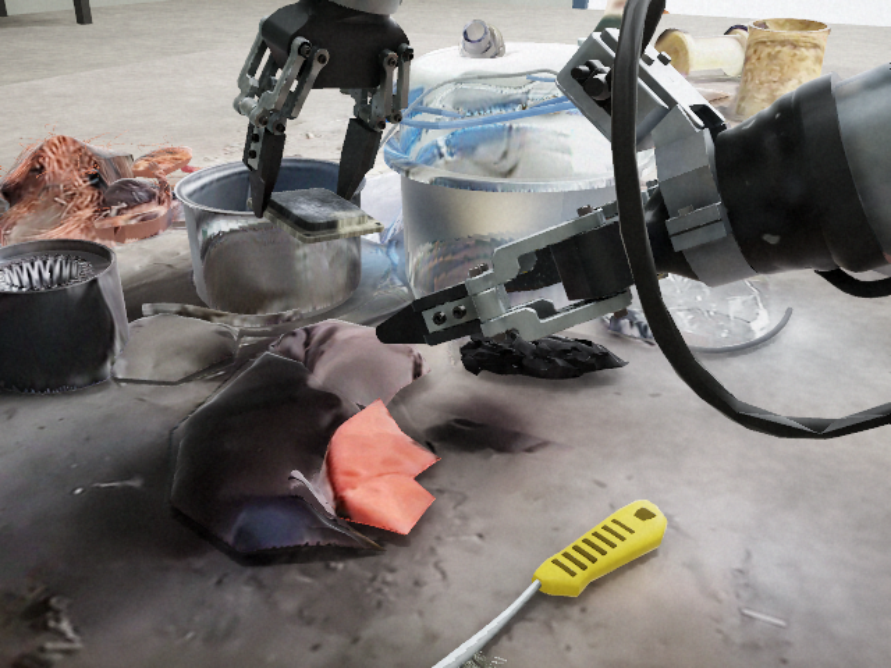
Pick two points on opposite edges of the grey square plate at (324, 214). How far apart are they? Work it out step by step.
Actual size ≈ 6.1 cm
Endpoints: (268, 220), (364, 210)
Size in pixels = √((364 − 268)² + (220 − 210)²) = 97 px
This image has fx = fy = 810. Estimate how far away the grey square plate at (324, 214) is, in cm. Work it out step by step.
Depth = focal length × actual size ÷ size in pixels = 810 × 6.1 ÷ 97 = 50.9 cm
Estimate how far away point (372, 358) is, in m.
0.59
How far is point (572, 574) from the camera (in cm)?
42.8
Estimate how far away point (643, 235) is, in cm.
17.4
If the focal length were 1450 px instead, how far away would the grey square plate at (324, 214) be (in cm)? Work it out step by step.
Depth = focal length × actual size ÷ size in pixels = 1450 × 6.1 ÷ 97 = 91.2 cm
